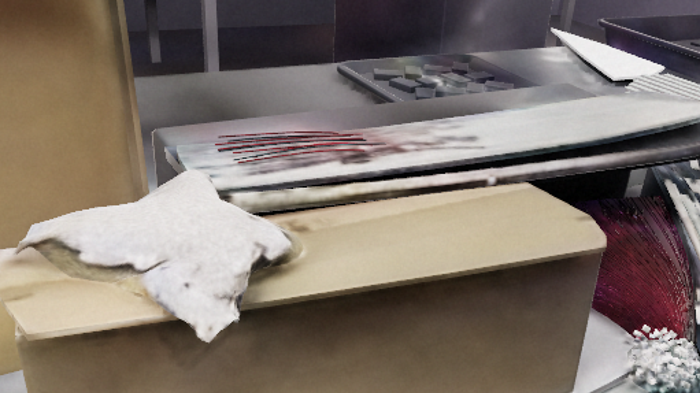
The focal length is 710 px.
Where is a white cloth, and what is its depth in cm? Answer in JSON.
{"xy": [166, 262], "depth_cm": 25.5}
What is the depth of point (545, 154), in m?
0.454
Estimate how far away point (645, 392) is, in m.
0.401
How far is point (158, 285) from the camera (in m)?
0.247
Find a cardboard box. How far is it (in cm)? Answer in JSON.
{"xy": [393, 330], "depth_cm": 30.9}
